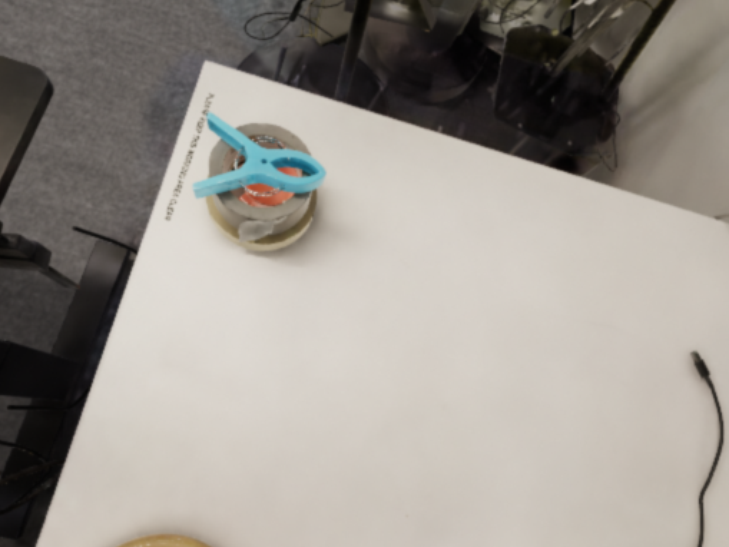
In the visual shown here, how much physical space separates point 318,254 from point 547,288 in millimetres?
276

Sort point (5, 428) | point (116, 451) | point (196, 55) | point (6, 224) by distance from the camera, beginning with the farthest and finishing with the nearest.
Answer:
1. point (196, 55)
2. point (6, 224)
3. point (5, 428)
4. point (116, 451)

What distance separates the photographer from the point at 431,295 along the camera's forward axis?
0.61 m

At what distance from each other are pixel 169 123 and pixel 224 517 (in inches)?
43.39

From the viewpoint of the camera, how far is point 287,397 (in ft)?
1.80

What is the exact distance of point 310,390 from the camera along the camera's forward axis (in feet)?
1.82

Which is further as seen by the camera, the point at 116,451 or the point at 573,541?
the point at 573,541

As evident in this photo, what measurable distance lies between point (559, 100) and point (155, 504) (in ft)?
3.32

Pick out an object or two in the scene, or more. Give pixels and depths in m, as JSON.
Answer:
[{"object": "blue plastic clamp", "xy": [264, 159], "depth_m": 0.525}, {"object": "black cable", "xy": [698, 361], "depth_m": 0.645}, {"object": "grey duct tape roll", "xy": [258, 218], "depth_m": 0.511}]

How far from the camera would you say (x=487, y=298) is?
2.030 feet

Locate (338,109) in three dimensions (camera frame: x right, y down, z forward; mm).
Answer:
(-30, -194, 638)

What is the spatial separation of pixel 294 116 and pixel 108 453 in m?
0.40

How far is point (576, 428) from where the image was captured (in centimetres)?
60.3

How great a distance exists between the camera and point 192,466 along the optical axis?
0.52 m

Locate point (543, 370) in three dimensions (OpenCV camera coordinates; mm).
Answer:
(206, 111, 611)

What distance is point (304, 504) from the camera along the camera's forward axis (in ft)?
1.74

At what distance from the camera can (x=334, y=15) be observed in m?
1.48

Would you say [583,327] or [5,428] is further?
[5,428]
